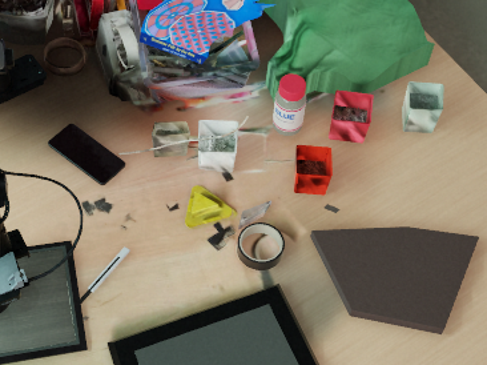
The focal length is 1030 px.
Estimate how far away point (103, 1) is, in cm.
213.8
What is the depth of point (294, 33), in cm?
216.5
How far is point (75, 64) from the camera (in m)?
2.13
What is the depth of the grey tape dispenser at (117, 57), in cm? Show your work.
True size ≈ 18.5 cm
Endpoints: (109, 12), (126, 101)
Size in pixels = sqrt((126 - 109)^2 + (101 - 12)^2) = 91 px
Distance from the camera = focal length * true size / size in pixels = 1030 * 18.5 / 91 = 209.4 cm
